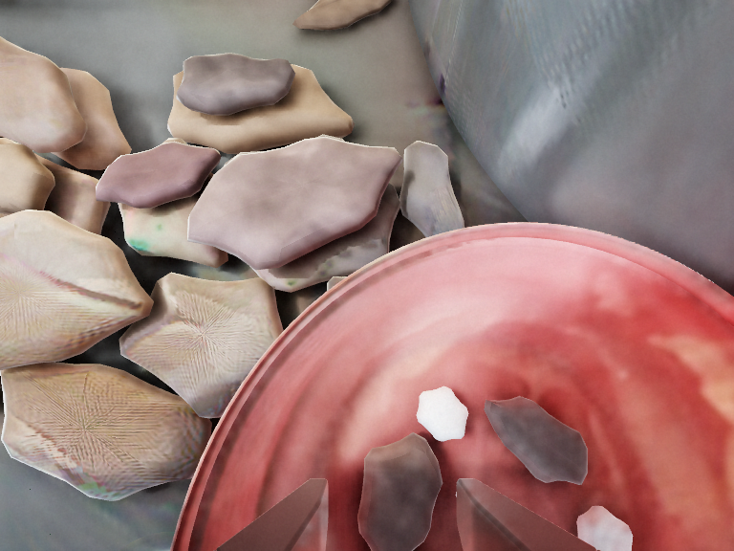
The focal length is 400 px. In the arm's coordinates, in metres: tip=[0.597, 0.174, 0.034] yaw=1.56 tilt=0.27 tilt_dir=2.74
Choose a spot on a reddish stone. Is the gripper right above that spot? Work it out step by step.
Reddish stone: pixel (149, 184)
Spot straight below the gripper: (387, 494)
Error right in the picture ≈ -0.062 m
Error up in the picture ≈ 0.076 m
Picture right, in the arm's axes = (cos(yaw), sin(yaw)) = (cos(1.56), sin(1.56)) = (0.011, 1.000)
Picture up, in the arm's axes = (-sin(yaw), cos(yaw)) = (-1.000, 0.011)
Move = error right × picture right + error up × picture up = -0.062 × (0.011, 1.000) + 0.076 × (-1.000, 0.011) = (-0.077, -0.061) m
Target = tip + move = (0.597, 0.174) + (-0.077, -0.061) = (0.520, 0.113) m
Length of the move = √((-0.077)² + (-0.061)²) = 0.098 m
Lined up (within 0.02 m)? 0.098 ≥ 0.02, so no
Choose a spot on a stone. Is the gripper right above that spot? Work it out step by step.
Stone: pixel (413, 495)
Spot straight below the gripper: (387, 494)
Error right in the picture ≈ 0.006 m
Error up in the picture ≈ -0.001 m
Picture right, in the arm's axes = (cos(yaw), sin(yaw)) = (cos(1.56), sin(1.56)) = (0.011, 1.000)
Picture up, in the arm's axes = (-sin(yaw), cos(yaw)) = (-1.000, 0.011)
Move = error right × picture right + error up × picture up = 0.006 × (0.011, 1.000) + (-0.001) × (-1.000, 0.011) = (0.001, 0.006) m
Target = tip + move = (0.597, 0.174) + (0.001, 0.006) = (0.598, 0.180) m
Length of the move = √(0.001² + 0.006²) = 0.006 m
Lined up (within 0.02 m)? 0.006 < 0.02, so yes
